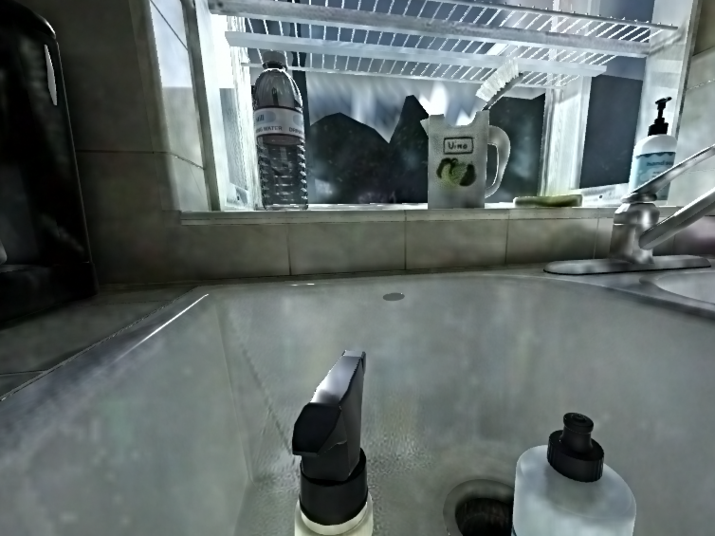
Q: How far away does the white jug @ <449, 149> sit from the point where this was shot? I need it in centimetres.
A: 61.6 centimeters, roughly.
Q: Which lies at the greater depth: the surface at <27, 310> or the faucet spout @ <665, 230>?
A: The farther one is the faucet spout @ <665, 230>.
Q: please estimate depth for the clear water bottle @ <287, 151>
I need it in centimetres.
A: Estimated at 43.0 centimeters.
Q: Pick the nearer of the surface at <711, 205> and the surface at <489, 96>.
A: The surface at <711, 205>, it seems.
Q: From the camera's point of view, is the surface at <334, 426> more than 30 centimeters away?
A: No.
